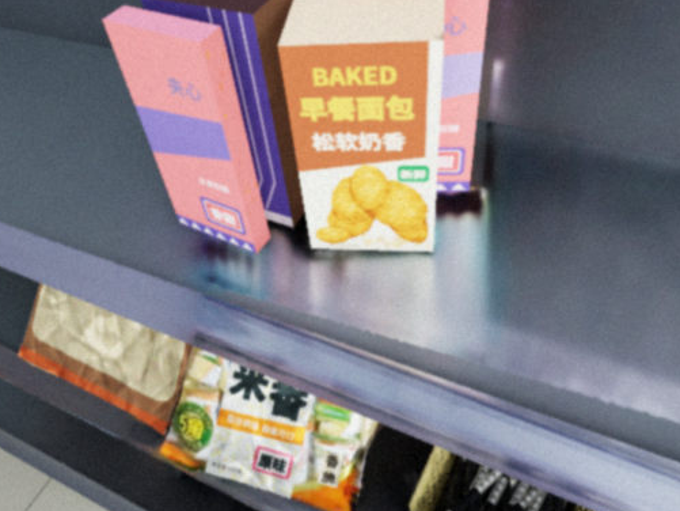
am i right that the spot at [542, 188] is further from camera than the baked bread box near [360, 180]
Yes
Next: the spot at [634, 397] or the spot at [405, 296], which is closer to the camera?
The spot at [634, 397]
please estimate depth for the spot at [549, 219]
0.544 metres
Which of the two, the spot at [642, 228] or the spot at [334, 95], is further from the camera?
The spot at [642, 228]
Range to the spot at [34, 133]?
0.702 metres
